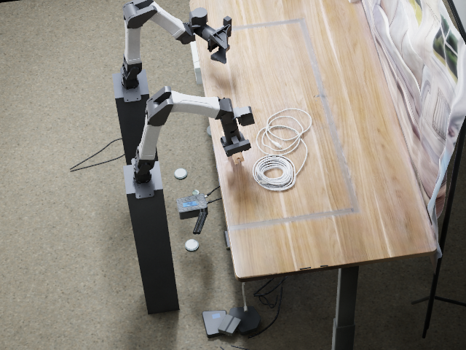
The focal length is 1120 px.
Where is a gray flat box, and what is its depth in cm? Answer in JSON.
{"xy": [212, 324], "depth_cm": 486.8}
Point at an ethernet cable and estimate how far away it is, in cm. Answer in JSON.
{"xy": [260, 175], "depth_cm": 425.3}
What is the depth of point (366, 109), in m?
4.485
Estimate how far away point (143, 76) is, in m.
4.649
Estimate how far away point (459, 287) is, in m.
4.974
